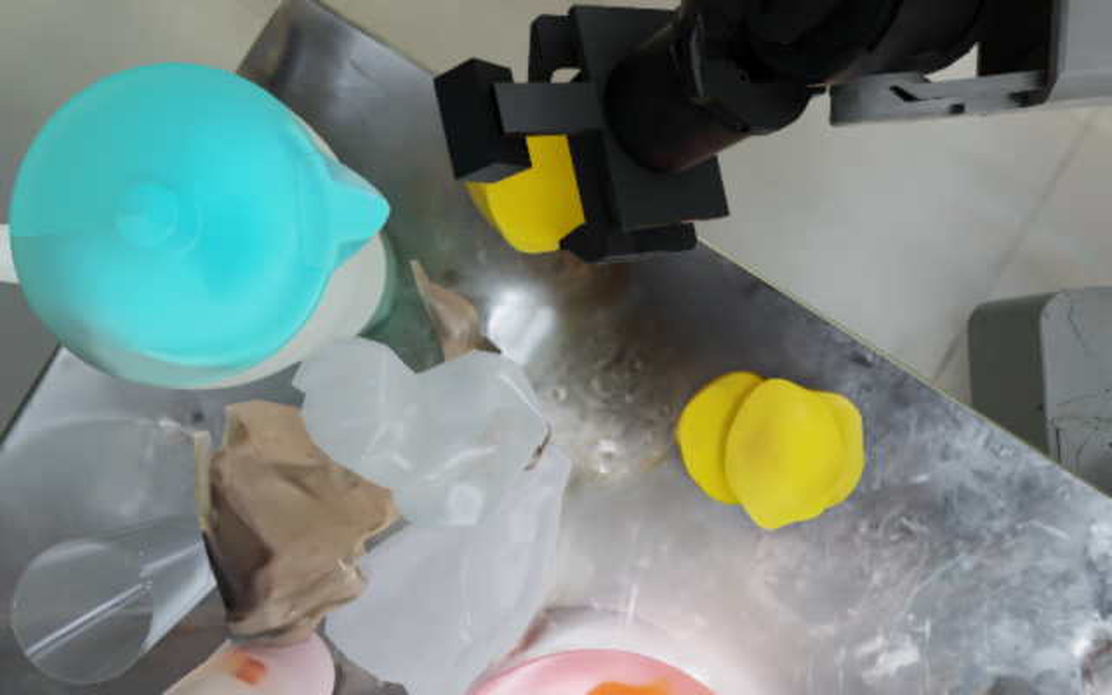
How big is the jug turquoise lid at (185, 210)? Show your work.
Actual size ≈ 13.8 cm
Edges: (71, 354), (276, 98)
Apparent size = √((276 - 71)² + (354 - 98)²) = 328 px
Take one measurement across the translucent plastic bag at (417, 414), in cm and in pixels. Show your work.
Actual size ≈ 9.2 cm
Edges: (365, 479), (469, 351)
Apparent size = √((469 - 365)² + (479 - 351)²) = 165 px
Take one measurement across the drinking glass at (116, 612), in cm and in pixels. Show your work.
Actual size ≈ 6.9 cm
Edges: (93, 534), (132, 665)
Apparent size = √((132 - 93)² + (665 - 534)²) = 137 px
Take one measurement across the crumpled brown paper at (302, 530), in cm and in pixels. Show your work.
Actual size ≈ 13.7 cm
Edges: (273, 403), (323, 618)
Apparent size = √((323 - 273)² + (618 - 403)²) = 221 px
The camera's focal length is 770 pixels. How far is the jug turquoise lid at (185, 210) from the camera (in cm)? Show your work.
Depth = focal length × actual size / apparent size = 770 × 13.8 / 328 = 32.4 cm
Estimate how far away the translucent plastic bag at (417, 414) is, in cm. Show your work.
Depth = focal length × actual size / apparent size = 770 × 9.2 / 165 = 42.9 cm
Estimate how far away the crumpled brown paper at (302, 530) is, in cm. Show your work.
Depth = focal length × actual size / apparent size = 770 × 13.7 / 221 = 47.7 cm
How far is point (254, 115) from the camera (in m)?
0.327
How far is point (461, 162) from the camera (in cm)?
30.6
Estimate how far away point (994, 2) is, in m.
0.244
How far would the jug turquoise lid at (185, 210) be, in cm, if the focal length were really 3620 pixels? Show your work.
Depth = focal length × actual size / apparent size = 3620 × 13.8 / 328 = 152.3 cm
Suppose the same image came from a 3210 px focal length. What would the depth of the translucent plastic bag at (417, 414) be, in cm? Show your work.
Depth = focal length × actual size / apparent size = 3210 × 9.2 / 165 = 179.0 cm
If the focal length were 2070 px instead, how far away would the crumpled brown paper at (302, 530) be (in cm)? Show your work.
Depth = focal length × actual size / apparent size = 2070 × 13.7 / 221 = 128.3 cm
